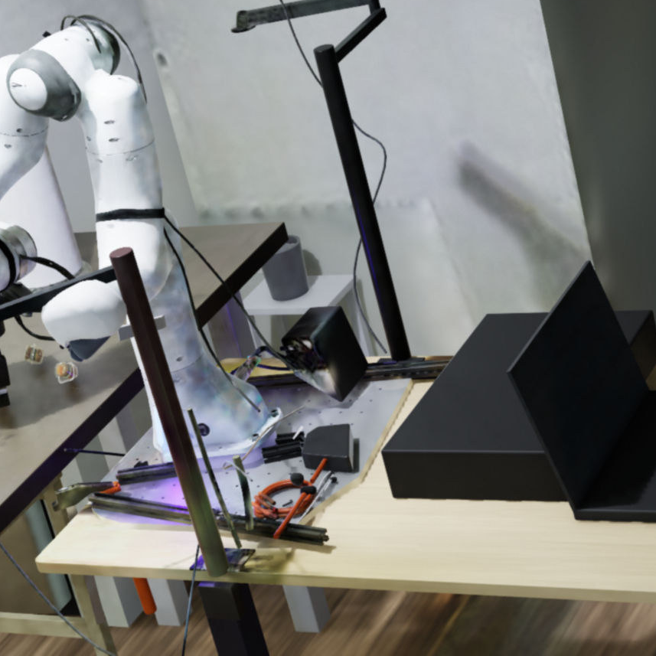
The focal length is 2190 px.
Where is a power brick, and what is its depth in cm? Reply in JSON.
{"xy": [314, 452], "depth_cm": 350.6}
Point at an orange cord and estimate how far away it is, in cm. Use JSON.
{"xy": [308, 487], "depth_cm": 342.1}
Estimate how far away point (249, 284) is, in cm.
518.2
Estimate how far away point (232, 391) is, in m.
3.60
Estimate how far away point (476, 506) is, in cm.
331.6
